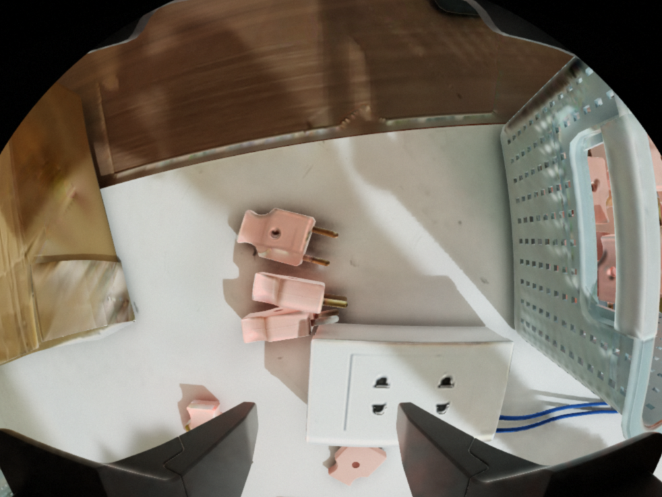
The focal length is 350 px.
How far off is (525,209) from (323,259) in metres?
0.13

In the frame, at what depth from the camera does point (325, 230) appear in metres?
0.22

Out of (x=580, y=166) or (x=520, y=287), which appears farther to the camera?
(x=520, y=287)

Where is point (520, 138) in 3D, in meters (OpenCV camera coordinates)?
(0.117, -0.068, 0.186)

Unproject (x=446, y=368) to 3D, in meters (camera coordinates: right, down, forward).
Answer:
(0.066, 0.068, 0.183)

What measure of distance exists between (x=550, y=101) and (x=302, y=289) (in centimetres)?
17.0

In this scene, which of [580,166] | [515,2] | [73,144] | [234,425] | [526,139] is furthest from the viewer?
[73,144]

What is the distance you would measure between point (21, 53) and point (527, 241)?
235mm

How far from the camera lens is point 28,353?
0.771 feet

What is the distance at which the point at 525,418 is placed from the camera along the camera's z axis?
200mm

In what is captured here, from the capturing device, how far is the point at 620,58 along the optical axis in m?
0.01

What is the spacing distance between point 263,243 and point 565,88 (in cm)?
18.9

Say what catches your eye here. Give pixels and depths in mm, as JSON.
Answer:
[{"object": "light blue basket", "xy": [587, 329], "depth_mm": 128}, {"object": "pink plug cover", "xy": [342, 470], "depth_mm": 222}, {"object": "blue cable", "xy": [506, 429], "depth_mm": 196}]

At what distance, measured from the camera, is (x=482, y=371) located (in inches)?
7.18

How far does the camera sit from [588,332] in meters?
0.13

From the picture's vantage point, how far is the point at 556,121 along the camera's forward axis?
0.459ft

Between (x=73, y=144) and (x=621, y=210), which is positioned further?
(x=73, y=144)

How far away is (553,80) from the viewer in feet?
0.45
